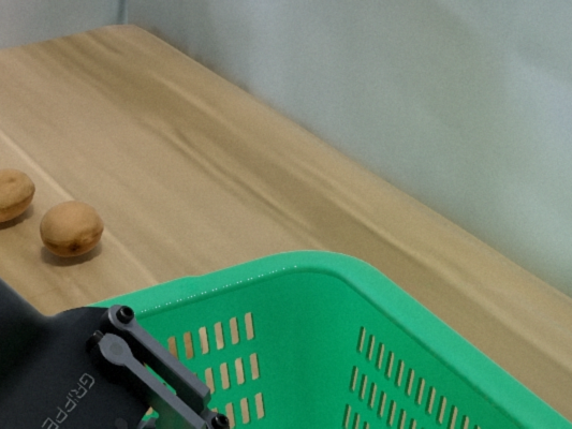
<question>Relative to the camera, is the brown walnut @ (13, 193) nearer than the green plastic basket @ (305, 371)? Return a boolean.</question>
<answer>false</answer>
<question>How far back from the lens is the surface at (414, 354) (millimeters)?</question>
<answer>493</answer>
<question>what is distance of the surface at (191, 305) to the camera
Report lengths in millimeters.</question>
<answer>520</answer>
